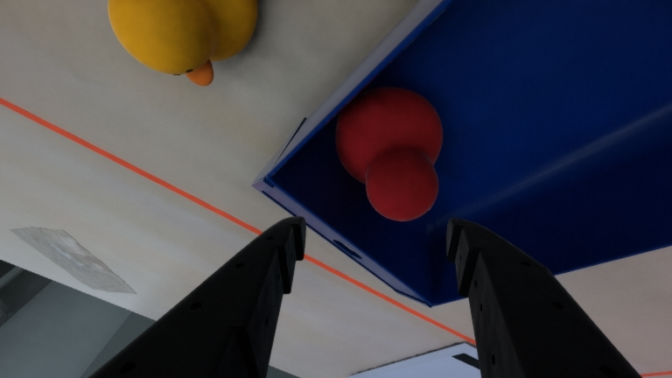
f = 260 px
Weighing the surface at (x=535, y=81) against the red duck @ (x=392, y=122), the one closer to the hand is the red duck @ (x=392, y=122).
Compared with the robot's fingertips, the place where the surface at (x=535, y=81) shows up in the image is higher.
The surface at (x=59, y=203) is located 0.28m from the end effector's fingertips.
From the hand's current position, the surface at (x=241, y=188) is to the left.
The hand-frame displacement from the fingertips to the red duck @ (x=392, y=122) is 0.02m to the right, 0.02m up and 0.03m forward.
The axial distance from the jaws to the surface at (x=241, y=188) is 0.09m.
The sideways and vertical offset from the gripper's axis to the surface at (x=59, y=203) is 0.24m to the left and 0.06m down.
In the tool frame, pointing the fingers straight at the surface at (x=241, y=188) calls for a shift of 0.07m to the left and 0.03m down.
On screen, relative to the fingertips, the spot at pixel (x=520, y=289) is lower.
